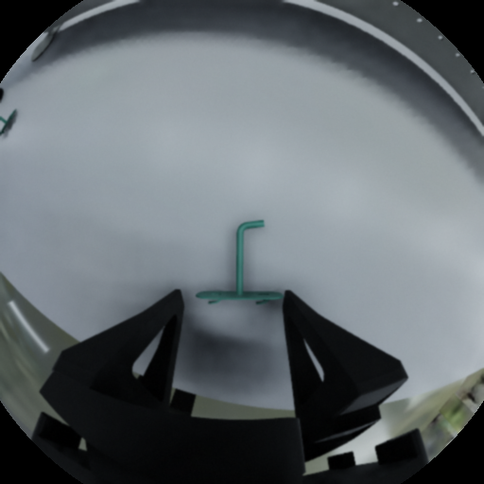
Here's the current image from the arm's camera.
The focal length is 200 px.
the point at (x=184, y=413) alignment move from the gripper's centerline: 11.6 cm to the left; 38.2 cm down.
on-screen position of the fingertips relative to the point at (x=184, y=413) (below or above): Above.
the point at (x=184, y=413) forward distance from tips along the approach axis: 1.6 cm.
